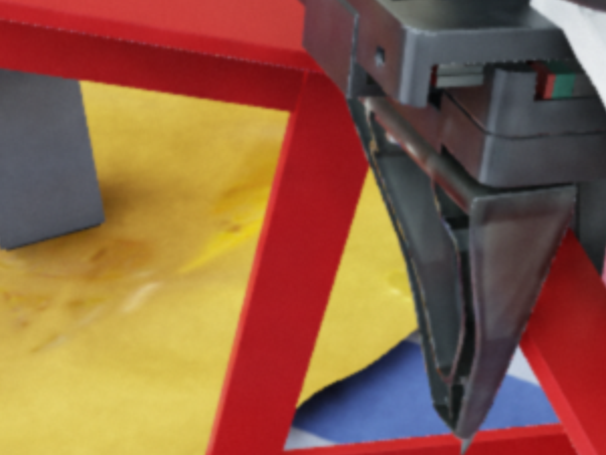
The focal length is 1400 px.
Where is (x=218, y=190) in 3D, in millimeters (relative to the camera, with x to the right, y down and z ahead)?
(-41, -18, 690)

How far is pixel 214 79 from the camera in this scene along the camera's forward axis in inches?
14.28

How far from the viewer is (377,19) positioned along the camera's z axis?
22.0cm

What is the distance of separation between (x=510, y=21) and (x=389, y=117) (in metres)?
0.05

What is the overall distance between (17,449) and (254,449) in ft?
0.50

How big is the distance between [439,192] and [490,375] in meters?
0.05

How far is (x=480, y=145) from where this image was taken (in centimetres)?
22.7

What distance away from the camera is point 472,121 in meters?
0.23

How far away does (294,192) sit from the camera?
0.39 metres

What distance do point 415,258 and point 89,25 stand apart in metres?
0.08

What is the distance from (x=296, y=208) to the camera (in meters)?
0.40

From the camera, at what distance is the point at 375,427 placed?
595 millimetres

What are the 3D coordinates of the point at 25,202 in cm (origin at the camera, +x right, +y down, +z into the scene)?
(-12.7, -1.1, 65.2)

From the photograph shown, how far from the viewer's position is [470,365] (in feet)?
0.91

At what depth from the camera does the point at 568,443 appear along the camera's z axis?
504 mm

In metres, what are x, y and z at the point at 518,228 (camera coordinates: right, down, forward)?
(0.036, 0.000, 0.235)

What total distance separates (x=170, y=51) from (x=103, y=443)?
0.871 feet
